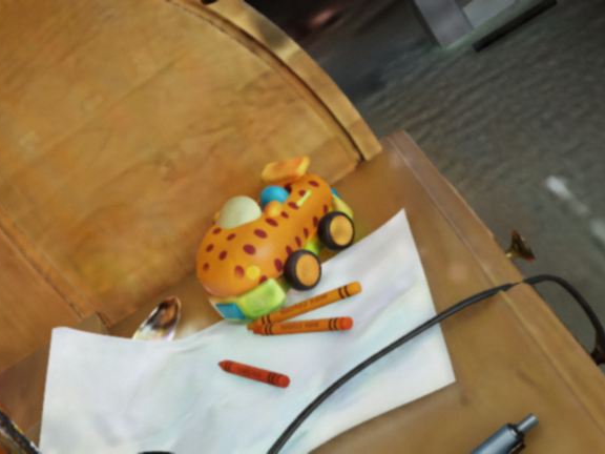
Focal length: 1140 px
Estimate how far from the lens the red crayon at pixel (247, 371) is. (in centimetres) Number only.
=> 71.0
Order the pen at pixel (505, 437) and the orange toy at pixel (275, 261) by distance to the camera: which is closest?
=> pen
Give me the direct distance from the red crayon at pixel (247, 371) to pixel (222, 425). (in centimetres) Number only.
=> 3.9
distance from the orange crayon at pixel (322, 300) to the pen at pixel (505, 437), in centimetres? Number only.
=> 23.6
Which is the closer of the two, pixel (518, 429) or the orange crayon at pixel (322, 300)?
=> pixel (518, 429)
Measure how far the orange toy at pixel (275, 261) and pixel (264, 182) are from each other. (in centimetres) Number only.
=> 9.3
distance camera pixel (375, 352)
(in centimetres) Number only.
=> 65.6
